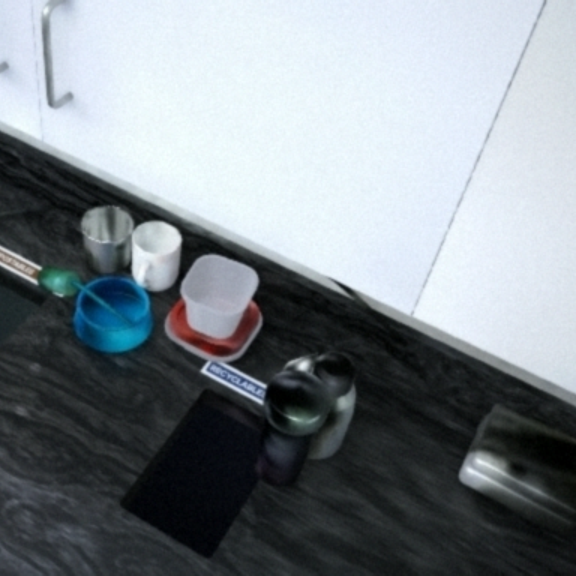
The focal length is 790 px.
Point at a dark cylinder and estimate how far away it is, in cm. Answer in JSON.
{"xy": [282, 438], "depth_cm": 100.8}
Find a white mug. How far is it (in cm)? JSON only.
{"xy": [155, 257], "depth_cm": 125.5}
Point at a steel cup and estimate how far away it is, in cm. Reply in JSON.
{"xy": [99, 231], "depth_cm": 136.5}
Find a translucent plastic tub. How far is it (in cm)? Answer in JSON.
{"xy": [231, 285], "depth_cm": 123.5}
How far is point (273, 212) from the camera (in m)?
0.729
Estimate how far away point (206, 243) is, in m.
1.285
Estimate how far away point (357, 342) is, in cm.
125.3
